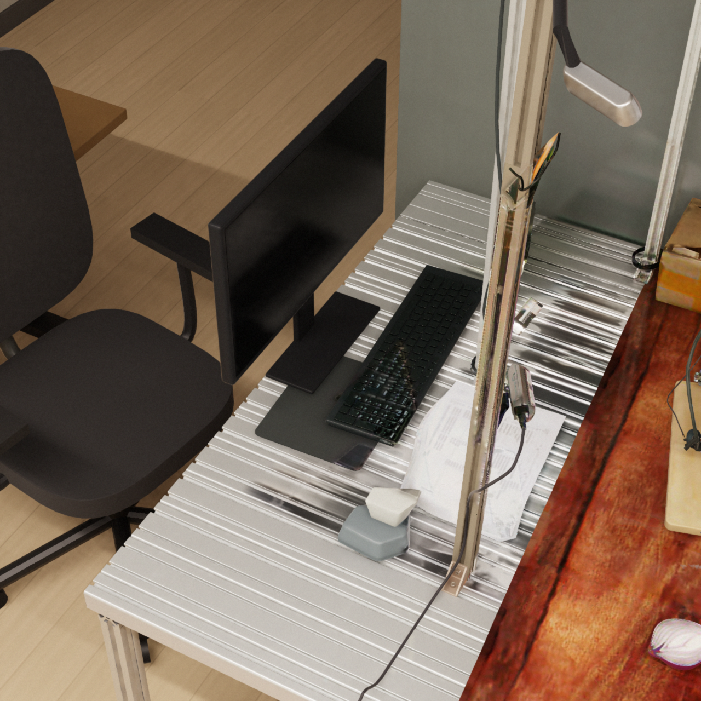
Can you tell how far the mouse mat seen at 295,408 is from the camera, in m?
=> It's 2.30 m away.
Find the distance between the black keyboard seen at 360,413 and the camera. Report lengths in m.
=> 2.27 m.
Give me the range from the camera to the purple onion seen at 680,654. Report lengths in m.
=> It's roughly 1.89 m from the lens.
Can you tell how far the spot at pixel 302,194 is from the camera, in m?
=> Approximately 2.17 m.
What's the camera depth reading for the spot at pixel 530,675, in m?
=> Approximately 1.91 m.
